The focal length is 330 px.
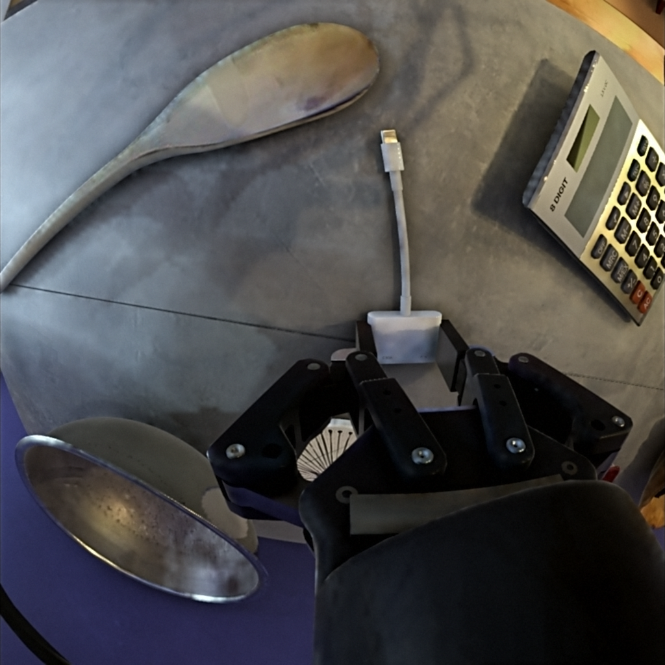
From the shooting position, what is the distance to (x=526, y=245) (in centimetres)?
14.5

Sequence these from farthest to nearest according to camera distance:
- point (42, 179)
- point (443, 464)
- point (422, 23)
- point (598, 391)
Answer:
point (598, 391)
point (42, 179)
point (422, 23)
point (443, 464)

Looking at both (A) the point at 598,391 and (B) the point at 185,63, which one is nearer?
(B) the point at 185,63

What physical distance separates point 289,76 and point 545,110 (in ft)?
0.418

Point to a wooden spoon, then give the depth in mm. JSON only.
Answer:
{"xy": [254, 90], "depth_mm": 114}

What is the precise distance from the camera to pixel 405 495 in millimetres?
65

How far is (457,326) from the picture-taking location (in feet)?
0.544

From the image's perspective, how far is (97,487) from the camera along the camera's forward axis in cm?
21.2

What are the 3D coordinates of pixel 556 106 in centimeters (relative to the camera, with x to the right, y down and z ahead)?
(11.6, -11.7, 11.1)

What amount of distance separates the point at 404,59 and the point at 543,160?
0.077m

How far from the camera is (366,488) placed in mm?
70

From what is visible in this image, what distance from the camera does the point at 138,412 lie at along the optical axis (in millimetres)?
201

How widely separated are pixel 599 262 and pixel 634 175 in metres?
0.056

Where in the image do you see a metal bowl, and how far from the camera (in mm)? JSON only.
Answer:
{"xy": [122, 471], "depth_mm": 117}

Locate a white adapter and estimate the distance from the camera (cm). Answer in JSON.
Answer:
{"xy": [405, 343], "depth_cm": 16.0}

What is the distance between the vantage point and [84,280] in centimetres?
15.9

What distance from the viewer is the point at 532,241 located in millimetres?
144

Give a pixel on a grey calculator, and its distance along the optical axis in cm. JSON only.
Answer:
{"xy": [610, 196], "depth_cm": 11.5}

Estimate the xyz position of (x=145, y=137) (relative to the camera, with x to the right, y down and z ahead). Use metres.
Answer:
(-0.088, -0.092, 0.116)

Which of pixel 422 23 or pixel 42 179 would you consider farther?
pixel 42 179

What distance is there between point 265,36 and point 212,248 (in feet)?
0.363
